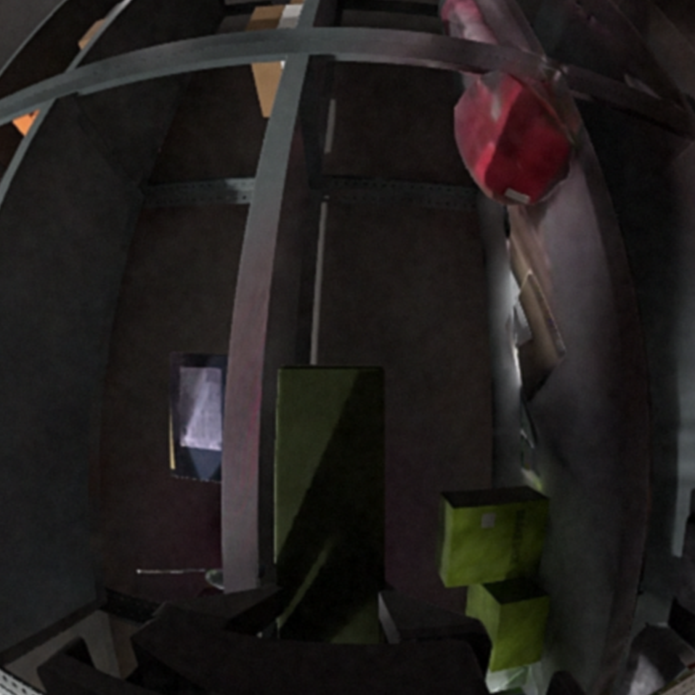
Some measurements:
<question>What's the distance to the green box at pixel x=493, y=524 from the camera position?</question>
<answer>42.6cm</answer>
<question>What's the distance to the spot at pixel x=60, y=437 from the camera position?</question>
<answer>57.0cm</answer>
<question>What's the distance to the spot at pixel x=103, y=116 from the camera position?</question>
<answer>58.4cm</answer>
<question>What's the distance to the spot at pixel x=21, y=284 from the camera position?</question>
<answer>46.0cm</answer>
<question>What's the distance to the spot at pixel x=325, y=103 from the camera position?</question>
<answer>84.6cm</answer>
